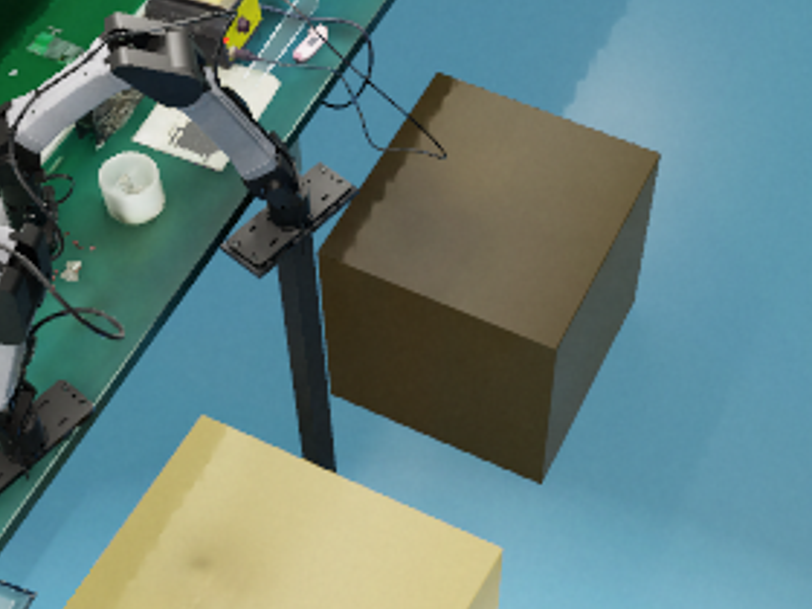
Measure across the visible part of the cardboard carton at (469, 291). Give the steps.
Actual span ~ 65.3 cm
Edges: (411, 428), (547, 110)
Apparent span = sqrt((547 - 411)**2 + (428 - 110)**2) = 346 px
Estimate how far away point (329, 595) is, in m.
2.40
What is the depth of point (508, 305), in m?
2.71
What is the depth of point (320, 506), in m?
2.48
